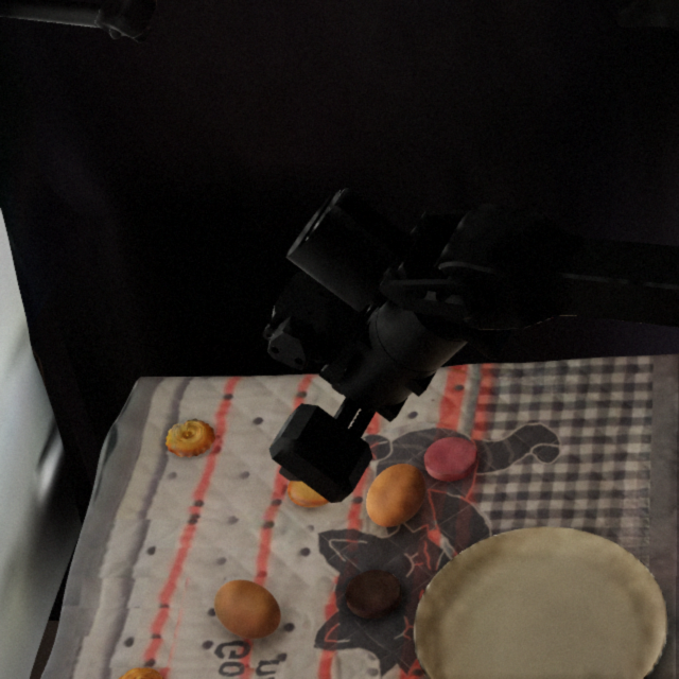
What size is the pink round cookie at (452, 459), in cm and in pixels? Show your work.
Physical size ≈ 4.6 cm
Edges: (424, 459), (478, 459)
Apparent size = 478 - 424 = 54 px
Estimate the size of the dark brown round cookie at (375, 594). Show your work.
Physical size ≈ 4.6 cm
Edges: (345, 594), (402, 594)
Apparent size = 402 - 345 = 57 px
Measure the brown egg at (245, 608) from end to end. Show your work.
Physical size ≈ 5.6 cm
Edges: (216, 594), (278, 625)
Apparent size = √((278 - 216)² + (625 - 594)²) = 69 px
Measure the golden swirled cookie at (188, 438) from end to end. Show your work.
Physical size ≈ 4.3 cm
Edges: (166, 444), (214, 432)
Apparent size = √((214 - 166)² + (444 - 432)²) = 49 px
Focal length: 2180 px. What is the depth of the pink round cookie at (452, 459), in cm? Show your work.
Depth = focal length · physical size / apparent size = 2180 · 4.6 / 54 = 185.7 cm
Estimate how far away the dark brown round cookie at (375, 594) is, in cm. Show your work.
Depth = focal length · physical size / apparent size = 2180 · 4.6 / 57 = 175.9 cm
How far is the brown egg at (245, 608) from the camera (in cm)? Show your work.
Depth = focal length · physical size / apparent size = 2180 · 5.6 / 69 = 176.9 cm
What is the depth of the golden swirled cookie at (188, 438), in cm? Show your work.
Depth = focal length · physical size / apparent size = 2180 · 4.3 / 49 = 191.3 cm
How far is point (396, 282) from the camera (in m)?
1.38
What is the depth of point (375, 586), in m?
1.74
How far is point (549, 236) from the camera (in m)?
1.36
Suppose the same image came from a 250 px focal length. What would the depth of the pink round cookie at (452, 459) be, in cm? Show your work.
Depth = focal length · physical size / apparent size = 250 · 4.6 / 54 = 21.3 cm
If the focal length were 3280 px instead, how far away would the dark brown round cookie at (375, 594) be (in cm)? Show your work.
Depth = focal length · physical size / apparent size = 3280 · 4.6 / 57 = 264.7 cm
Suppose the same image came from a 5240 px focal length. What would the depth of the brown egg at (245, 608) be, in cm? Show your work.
Depth = focal length · physical size / apparent size = 5240 · 5.6 / 69 = 425.3 cm
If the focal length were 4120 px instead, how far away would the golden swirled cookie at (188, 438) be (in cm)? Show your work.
Depth = focal length · physical size / apparent size = 4120 · 4.3 / 49 = 361.6 cm
